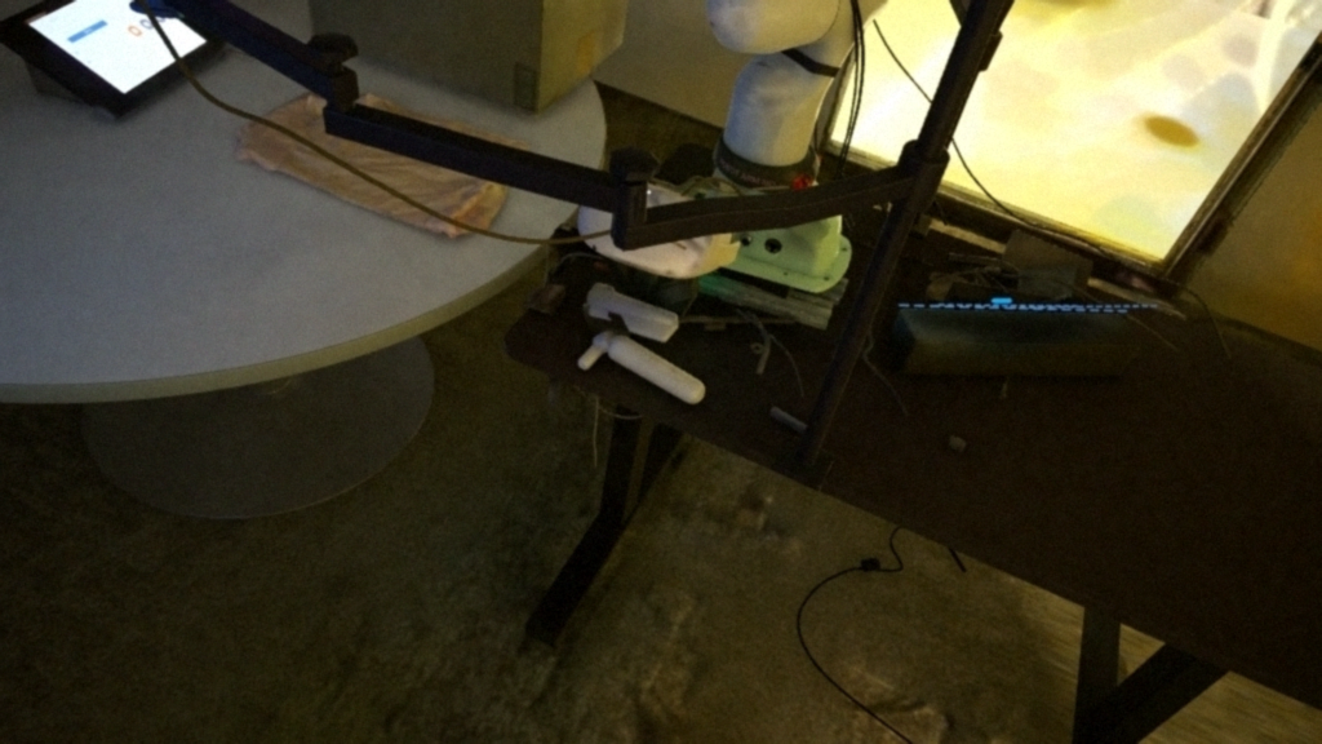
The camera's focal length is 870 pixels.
Q1. From the image, estimate how long the long rectangular box at pixel column 1087, row 350 really is.
Options: 146 mm | 224 mm | 96 mm | 341 mm
A1. 341 mm

Q2. Compared to 50 mm, is the long rectangular box at pixel column 1087, row 350 wider?
Options: No | Yes
A2. Yes

Q3. Let me know the depth of the long rectangular box at pixel column 1087, row 350.
Options: 1154 mm | 1924 mm
A3. 1154 mm

